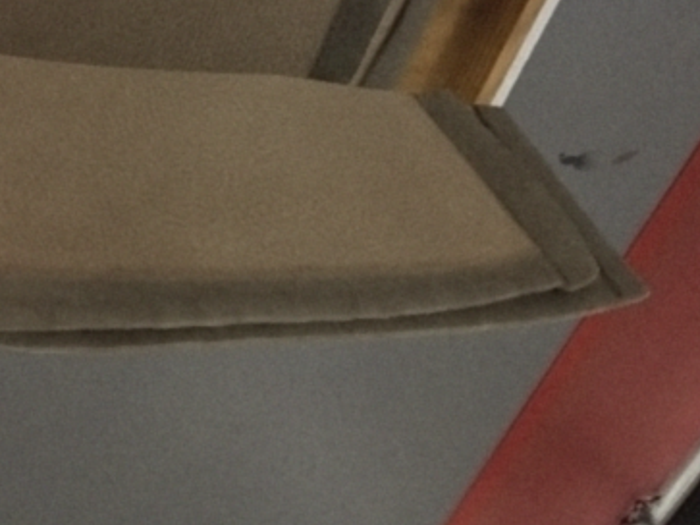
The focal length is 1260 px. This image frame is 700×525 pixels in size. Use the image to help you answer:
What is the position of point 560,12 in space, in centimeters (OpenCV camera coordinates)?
(29.1, -34.6, 175.5)

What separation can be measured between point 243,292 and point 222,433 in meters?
1.771

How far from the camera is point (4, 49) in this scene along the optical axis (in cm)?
34.5

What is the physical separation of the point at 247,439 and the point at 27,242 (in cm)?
184.8

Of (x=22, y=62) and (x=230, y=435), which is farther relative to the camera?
(x=230, y=435)

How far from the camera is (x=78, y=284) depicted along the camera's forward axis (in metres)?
0.241

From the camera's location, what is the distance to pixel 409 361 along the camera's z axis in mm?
2162

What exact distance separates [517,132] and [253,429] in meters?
1.701

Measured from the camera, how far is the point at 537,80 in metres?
1.828

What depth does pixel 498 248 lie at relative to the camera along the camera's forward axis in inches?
13.00

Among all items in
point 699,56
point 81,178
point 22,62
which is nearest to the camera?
point 81,178

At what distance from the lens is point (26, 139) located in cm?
26.7

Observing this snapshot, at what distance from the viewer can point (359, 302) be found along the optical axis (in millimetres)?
285

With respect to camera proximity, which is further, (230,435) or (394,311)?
(230,435)

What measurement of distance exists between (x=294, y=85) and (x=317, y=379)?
1.727 meters

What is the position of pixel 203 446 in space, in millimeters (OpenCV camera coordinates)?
(-234, 294, 2006)

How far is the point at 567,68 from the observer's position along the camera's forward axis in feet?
6.064
